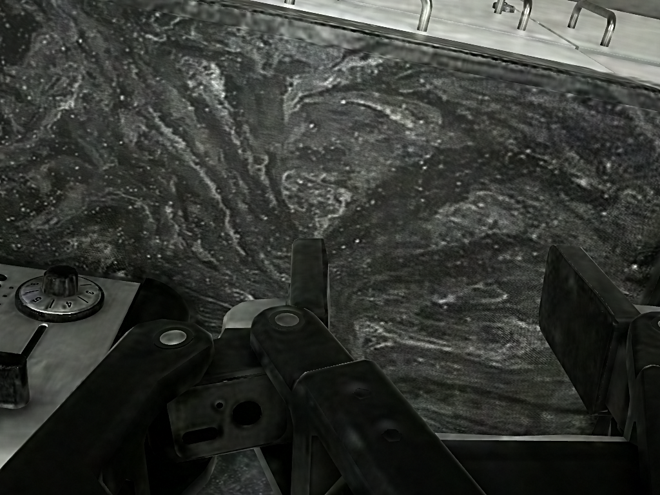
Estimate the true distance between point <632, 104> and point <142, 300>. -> 0.330 meters
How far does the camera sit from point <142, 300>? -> 0.472 meters
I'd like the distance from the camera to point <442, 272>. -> 0.500 meters
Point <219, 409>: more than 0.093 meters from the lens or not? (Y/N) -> Y
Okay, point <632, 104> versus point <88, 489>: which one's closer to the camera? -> point <88, 489>
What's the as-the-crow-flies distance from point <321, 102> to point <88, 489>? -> 0.382 meters
